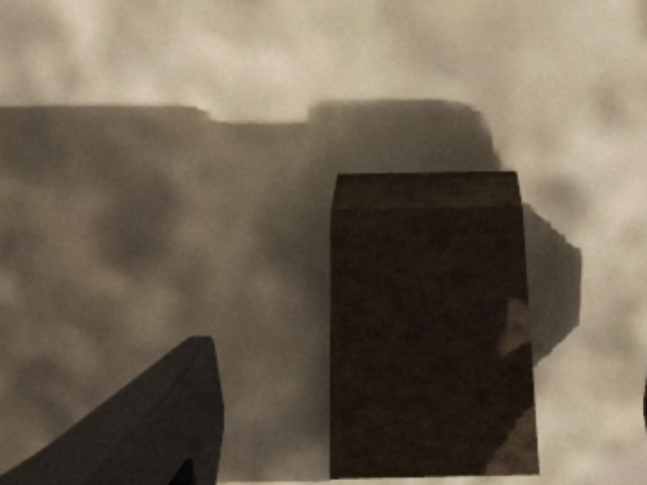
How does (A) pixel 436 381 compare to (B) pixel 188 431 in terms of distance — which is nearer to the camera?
(B) pixel 188 431

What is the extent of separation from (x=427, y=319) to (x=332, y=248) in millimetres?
18

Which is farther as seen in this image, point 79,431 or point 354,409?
point 354,409

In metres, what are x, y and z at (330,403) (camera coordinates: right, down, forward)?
(0.002, 0.024, 0.139)

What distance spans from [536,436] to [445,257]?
0.04m

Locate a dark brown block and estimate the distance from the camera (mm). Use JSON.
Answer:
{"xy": [436, 369], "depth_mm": 132}

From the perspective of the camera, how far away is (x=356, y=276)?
0.397ft

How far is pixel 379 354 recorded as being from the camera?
5.15 inches

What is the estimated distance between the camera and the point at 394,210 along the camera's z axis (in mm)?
113

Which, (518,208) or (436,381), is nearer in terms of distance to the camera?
(518,208)

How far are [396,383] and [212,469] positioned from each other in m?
0.03

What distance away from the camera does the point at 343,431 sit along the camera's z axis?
0.14 metres

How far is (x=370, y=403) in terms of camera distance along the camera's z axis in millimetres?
138

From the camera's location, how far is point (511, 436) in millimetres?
141

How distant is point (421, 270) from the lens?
11.9 cm

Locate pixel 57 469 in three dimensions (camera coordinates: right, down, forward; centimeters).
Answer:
(-2.2, 1.9, 8.1)

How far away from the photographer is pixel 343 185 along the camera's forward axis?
11.8 centimetres
